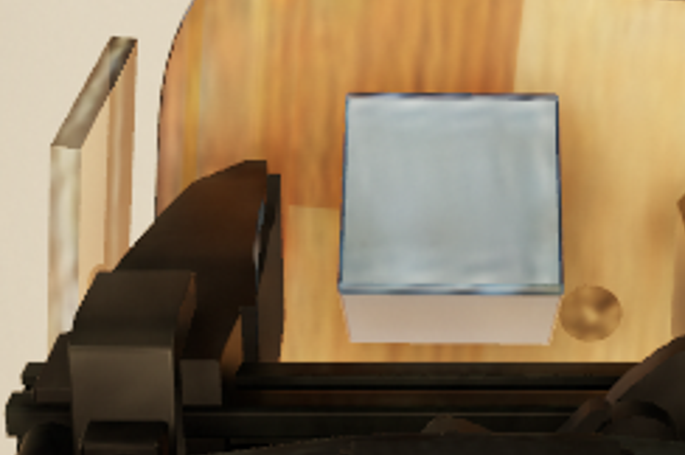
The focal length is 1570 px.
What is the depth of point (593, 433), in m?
0.147
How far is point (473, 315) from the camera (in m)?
0.214
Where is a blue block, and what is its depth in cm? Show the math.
Pixel: (492, 212)
Edge pixels: (450, 93), (450, 341)
Size in pixels = 341 − 93 = 248 px
Real size ≈ 3.6 cm
Distance = focal length × real size ÷ size in pixels = 1570 × 3.6 ÷ 248 = 22.8 cm
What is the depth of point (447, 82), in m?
0.217
